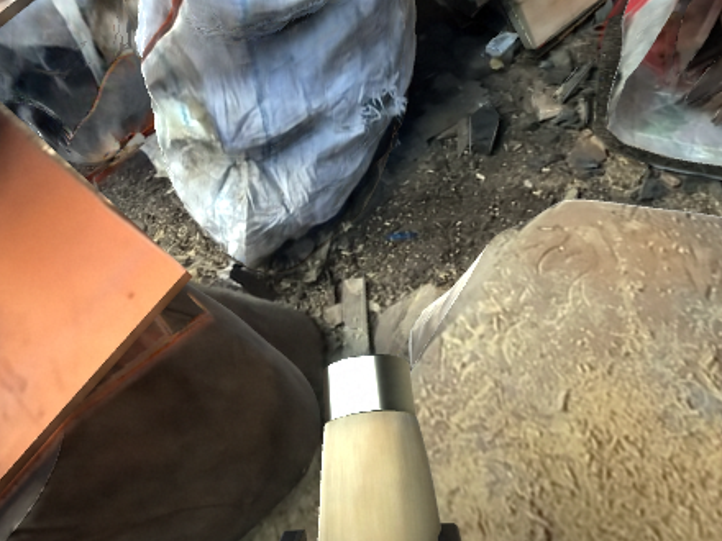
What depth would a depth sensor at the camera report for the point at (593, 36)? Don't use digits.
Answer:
six hundred forty-nine millimetres
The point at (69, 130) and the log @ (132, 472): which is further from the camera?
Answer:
the point at (69, 130)
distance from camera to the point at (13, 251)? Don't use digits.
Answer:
two hundred one millimetres
